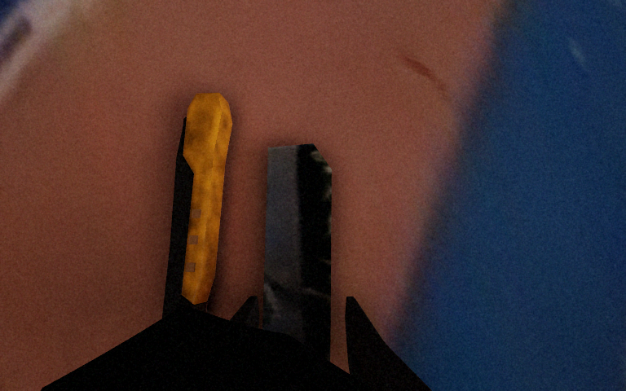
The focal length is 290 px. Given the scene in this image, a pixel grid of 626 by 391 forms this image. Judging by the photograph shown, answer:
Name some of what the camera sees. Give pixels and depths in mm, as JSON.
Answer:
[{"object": "yellow utility knife", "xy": [185, 261], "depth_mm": 130}, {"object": "dark flat bar", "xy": [293, 177], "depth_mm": 143}]

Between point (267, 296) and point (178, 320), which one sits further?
point (267, 296)

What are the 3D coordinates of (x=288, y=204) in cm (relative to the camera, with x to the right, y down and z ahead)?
(-1.2, 0.4, 14.0)

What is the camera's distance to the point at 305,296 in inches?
5.11

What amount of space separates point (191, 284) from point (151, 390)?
120 mm

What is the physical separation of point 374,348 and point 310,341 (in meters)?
0.045

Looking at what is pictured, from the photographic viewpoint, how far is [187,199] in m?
0.138

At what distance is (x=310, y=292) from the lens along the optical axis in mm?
130

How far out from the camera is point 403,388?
0.072 meters

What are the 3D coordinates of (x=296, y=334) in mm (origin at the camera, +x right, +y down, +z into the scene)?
(-7, 61, 126)

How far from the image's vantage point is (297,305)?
0.129 metres

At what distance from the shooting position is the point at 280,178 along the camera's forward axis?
143 millimetres

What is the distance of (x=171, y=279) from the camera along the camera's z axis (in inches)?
5.10

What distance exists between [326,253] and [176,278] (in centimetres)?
6.8

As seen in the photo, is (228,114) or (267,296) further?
(228,114)

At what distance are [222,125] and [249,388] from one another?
143 mm

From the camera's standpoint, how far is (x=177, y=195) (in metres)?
0.139
